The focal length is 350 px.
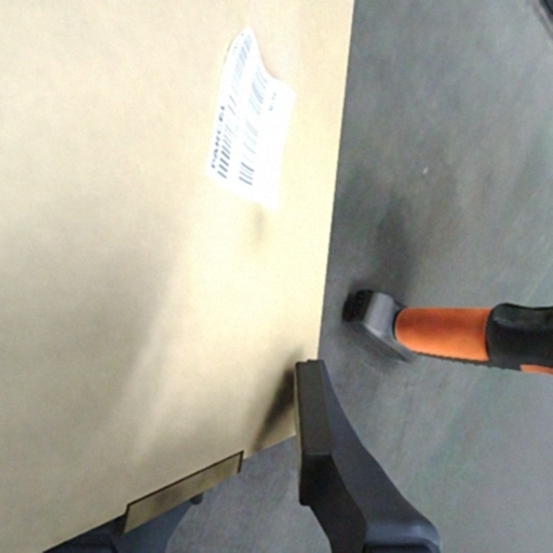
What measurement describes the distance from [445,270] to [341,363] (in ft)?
0.529

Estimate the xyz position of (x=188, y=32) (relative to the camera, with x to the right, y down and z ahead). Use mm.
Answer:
(-23, -63, 92)

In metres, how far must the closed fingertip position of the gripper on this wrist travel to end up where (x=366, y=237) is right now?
0.195

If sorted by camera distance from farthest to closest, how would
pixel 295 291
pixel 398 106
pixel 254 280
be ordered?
pixel 398 106, pixel 295 291, pixel 254 280

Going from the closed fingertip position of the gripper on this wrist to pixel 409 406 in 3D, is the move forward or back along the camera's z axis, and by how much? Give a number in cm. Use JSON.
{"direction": "forward", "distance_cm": 17.0}

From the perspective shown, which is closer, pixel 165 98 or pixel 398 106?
pixel 165 98

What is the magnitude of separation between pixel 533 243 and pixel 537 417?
0.713 ft

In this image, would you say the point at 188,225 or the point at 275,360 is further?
the point at 275,360

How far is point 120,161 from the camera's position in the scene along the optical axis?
0.076 meters

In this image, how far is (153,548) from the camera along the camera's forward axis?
9.7 cm

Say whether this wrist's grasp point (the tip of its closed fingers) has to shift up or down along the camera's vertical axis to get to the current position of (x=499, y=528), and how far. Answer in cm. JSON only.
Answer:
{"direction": "down", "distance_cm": 22.4}

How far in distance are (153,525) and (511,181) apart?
0.510 meters

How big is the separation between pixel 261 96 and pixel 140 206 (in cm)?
6.6

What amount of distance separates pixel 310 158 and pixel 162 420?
11.7 cm

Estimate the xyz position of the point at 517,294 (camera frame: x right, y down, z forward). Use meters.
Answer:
(0.293, 0.022, 0.428)

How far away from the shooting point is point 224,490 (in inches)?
8.65

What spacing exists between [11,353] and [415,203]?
0.342 metres

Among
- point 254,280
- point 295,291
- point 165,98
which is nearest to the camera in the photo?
point 165,98

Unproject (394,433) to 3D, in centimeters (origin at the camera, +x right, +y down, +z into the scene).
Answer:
(10.1, 13.4, 30.1)

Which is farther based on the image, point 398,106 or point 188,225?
point 398,106

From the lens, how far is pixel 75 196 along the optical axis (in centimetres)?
6.8

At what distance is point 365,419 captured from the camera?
285mm

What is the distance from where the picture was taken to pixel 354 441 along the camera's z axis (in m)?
0.104

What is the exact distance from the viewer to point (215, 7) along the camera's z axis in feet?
0.328

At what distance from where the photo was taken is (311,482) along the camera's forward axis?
0.348ft

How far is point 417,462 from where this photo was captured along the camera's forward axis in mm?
313

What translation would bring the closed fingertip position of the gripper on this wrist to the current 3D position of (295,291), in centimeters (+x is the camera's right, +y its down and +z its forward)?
(1.6, -3.5, 0.1)
